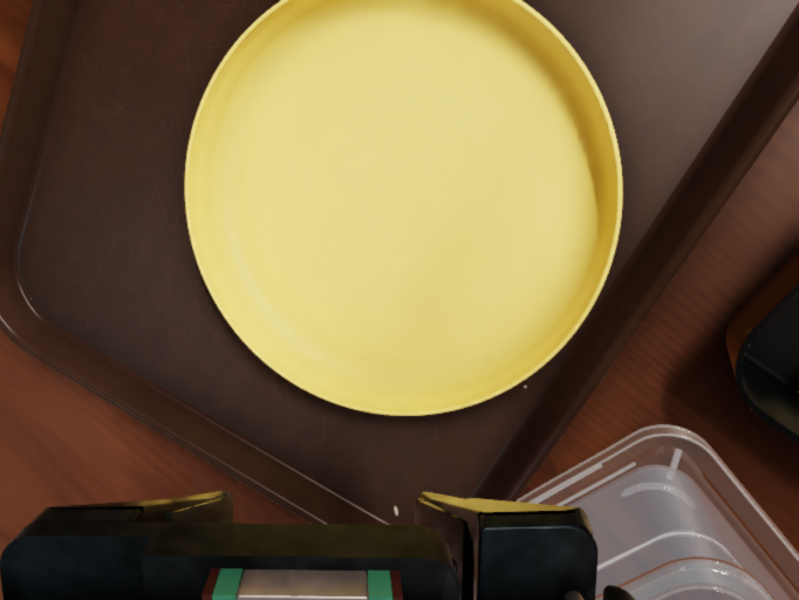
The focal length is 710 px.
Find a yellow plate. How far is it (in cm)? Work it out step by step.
Position in the image: (368, 273)
Edges: (185, 208), (622, 208)
Size in the image = 622 - 185 = 437 px
Actual size ≈ 18.8 cm
Depth = focal length · actual size / size in the image = 710 · 18.8 / 437 = 30.5 cm
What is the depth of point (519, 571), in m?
0.121
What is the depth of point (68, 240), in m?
0.368
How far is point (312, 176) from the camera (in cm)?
31.9
